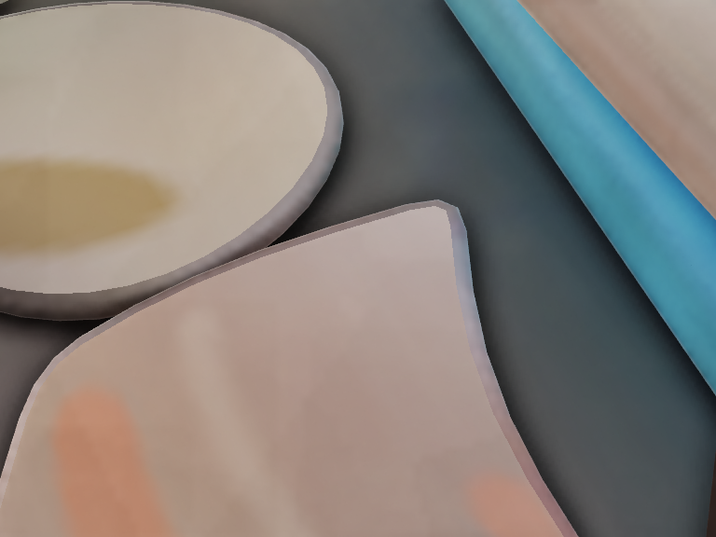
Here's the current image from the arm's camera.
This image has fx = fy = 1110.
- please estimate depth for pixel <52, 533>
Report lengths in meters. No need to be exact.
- I'd say 0.11 m.
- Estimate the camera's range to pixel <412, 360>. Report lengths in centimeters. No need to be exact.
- It's roughly 12 cm from the lens.
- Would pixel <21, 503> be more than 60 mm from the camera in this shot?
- yes
